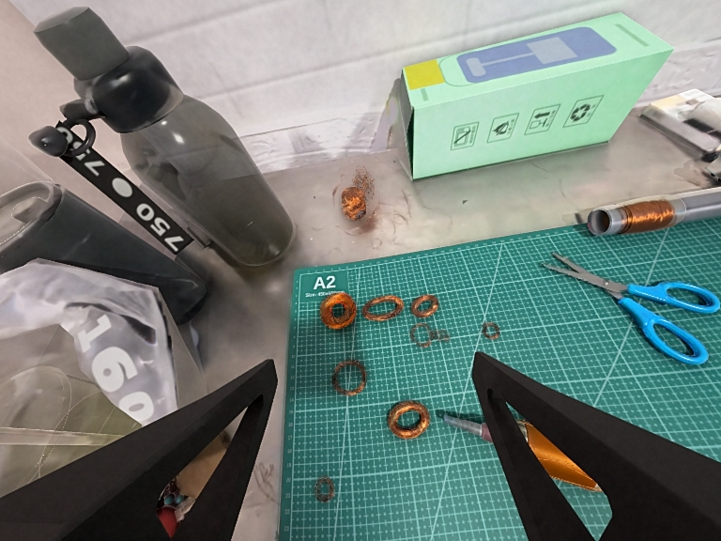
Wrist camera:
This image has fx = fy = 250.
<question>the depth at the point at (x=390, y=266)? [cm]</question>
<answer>32.1 centimetres</answer>
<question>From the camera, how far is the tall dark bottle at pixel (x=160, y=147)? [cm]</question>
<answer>21.1 centimetres</answer>
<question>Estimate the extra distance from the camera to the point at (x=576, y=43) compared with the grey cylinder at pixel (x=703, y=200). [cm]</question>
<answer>4.6 centimetres</answer>
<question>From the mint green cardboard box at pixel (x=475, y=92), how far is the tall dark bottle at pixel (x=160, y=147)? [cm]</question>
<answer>33.0 centimetres</answer>
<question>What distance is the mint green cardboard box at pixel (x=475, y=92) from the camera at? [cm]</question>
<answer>29.1 centimetres</answer>
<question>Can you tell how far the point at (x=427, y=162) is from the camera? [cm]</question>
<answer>36.3 centimetres</answer>
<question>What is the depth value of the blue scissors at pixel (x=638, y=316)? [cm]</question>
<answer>23.3 centimetres</answer>
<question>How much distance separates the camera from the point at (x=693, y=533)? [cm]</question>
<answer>3.7 centimetres</answer>
